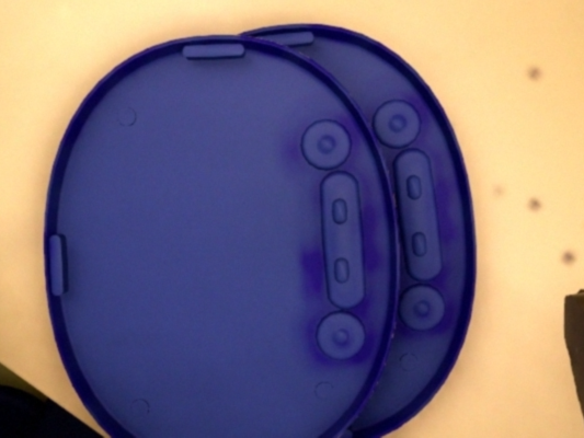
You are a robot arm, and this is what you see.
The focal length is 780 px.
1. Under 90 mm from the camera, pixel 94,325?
no
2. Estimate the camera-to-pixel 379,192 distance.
145 mm
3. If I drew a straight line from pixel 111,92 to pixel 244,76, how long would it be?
25 mm
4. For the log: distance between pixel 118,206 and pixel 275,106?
35 mm
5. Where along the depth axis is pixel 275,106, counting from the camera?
145 mm
